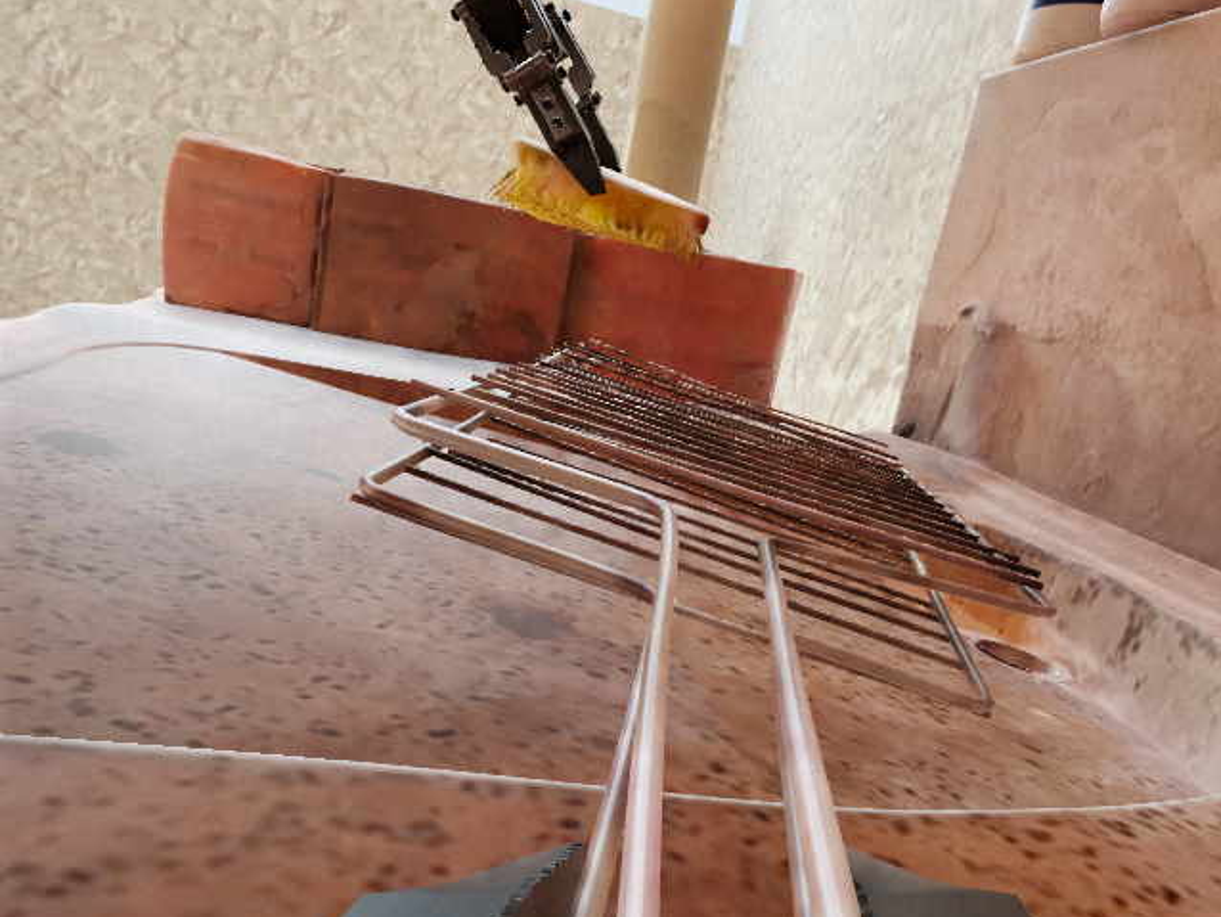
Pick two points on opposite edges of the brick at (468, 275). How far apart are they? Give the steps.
Actual size ≈ 18.3 cm
Edge pixels: (319, 248), (564, 293)
Size in the image = sqrt((564 - 319)^2 + (293 - 248)^2) = 249 px
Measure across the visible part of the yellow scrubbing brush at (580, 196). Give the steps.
Actual size ≈ 11.1 cm
Edge pixels: (510, 170), (702, 243)
Size in the image = sqrt((702 - 510)^2 + (243 - 170)^2) = 205 px
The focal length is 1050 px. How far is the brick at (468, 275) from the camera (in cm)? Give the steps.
Depth = focal length * actual size / size in the image = 1050 * 18.3 / 249 = 77.2 cm
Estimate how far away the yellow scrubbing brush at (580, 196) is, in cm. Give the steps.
Depth = focal length * actual size / size in the image = 1050 * 11.1 / 205 = 56.9 cm
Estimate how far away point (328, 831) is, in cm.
14.2
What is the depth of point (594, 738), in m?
0.234
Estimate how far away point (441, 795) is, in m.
0.159
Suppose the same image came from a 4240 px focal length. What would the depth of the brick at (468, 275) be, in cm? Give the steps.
Depth = focal length * actual size / size in the image = 4240 * 18.3 / 249 = 311.6 cm
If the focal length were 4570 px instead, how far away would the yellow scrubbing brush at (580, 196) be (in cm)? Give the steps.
Depth = focal length * actual size / size in the image = 4570 * 11.1 / 205 = 247.4 cm
